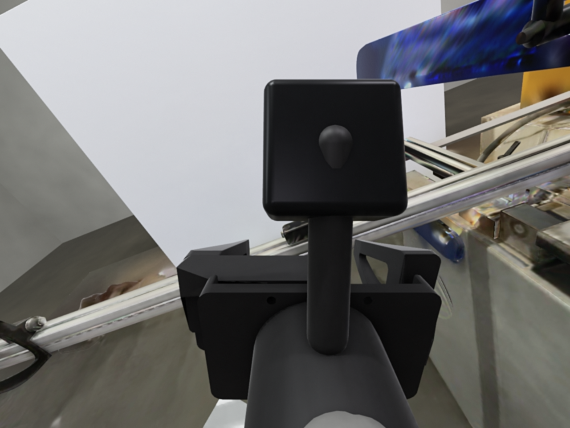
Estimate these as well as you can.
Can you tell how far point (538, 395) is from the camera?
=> 391mm
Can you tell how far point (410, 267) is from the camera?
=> 127mm
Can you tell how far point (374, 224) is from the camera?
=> 363mm
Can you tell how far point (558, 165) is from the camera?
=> 351mm
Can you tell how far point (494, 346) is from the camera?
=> 467mm
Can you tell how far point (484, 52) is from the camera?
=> 254mm
